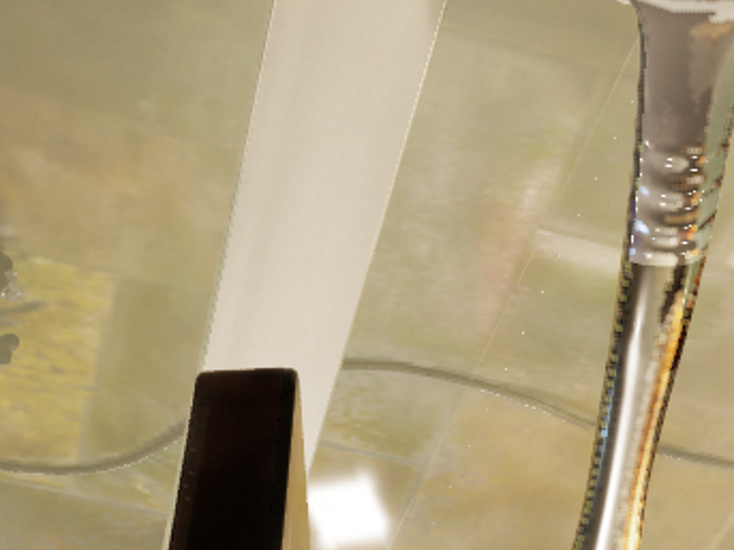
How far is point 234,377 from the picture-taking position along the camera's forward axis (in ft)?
0.327

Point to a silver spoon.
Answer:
[711, 20]

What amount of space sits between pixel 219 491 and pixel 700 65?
4.4cm

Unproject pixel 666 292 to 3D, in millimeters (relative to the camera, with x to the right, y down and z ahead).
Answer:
(23, 1, 110)

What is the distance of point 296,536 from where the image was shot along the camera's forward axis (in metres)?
0.100

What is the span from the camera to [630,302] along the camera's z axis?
111 mm

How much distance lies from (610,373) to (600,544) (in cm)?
2.6

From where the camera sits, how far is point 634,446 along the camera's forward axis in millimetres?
126

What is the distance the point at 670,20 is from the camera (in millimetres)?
96

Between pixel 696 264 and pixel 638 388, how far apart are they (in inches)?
0.60

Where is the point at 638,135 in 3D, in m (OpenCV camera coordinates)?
(0.019, -0.010, 0.101)

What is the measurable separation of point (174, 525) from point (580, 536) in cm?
6.0

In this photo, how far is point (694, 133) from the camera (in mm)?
100

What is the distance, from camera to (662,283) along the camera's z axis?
10.9 cm

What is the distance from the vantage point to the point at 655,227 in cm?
10.5
